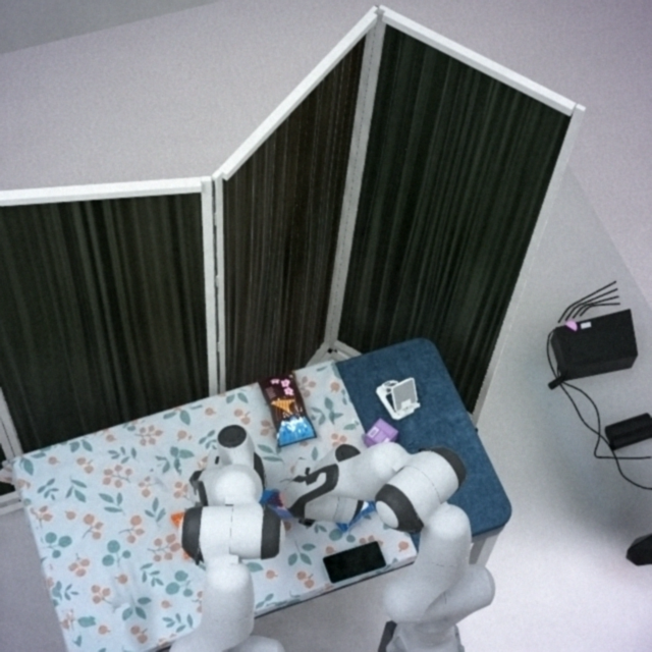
pixel [188, 433] camera depth	367 cm.
viewer distance to pixel [262, 515]	287 cm.
viewer distance to the black smartphone at pixel [363, 563]	350 cm.
the black smartphone at pixel [363, 563] to pixel [200, 259] straight line	89 cm.
viewer distance to the white phone stand at pixel [405, 399]	370 cm.
estimated depth of pixel [200, 259]	323 cm.
pixel [444, 636] camera range	325 cm.
